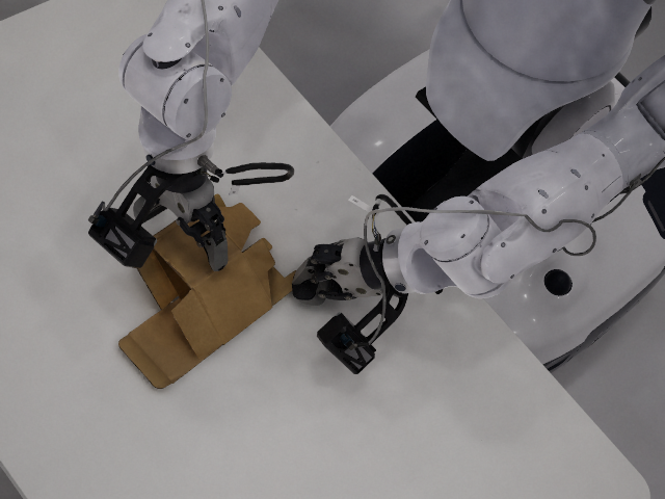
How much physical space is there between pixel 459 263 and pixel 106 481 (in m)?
0.447

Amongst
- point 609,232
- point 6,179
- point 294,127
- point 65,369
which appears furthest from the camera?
point 609,232

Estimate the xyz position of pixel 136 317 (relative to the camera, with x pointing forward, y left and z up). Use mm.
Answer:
(1288, 230, -80)

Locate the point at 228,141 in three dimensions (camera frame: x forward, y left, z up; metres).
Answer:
(1.441, 0.137, 0.141)

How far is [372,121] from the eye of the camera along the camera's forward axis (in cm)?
195.6

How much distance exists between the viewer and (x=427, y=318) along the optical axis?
4.515 ft

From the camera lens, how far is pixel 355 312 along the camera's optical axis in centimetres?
135.7

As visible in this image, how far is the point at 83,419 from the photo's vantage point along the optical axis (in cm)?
121.3

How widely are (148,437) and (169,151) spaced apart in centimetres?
32.4

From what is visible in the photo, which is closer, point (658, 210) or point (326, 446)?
point (326, 446)

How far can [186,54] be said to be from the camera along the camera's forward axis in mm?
1075

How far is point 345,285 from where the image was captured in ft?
4.268

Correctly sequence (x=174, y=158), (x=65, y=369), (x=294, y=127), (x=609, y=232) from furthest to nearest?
(x=609, y=232)
(x=294, y=127)
(x=65, y=369)
(x=174, y=158)

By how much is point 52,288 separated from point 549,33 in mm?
646

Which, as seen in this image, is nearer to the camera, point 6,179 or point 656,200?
point 6,179

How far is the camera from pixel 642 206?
6.496ft

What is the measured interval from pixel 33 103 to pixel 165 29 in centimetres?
38.4

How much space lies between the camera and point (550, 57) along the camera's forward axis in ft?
4.235

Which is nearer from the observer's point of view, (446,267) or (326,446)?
(446,267)

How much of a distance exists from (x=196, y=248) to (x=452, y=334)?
33.7 centimetres

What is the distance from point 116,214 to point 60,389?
212mm

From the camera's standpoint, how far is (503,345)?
138.1 cm

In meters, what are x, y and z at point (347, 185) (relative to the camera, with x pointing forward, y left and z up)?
(1.449, -0.020, 0.084)
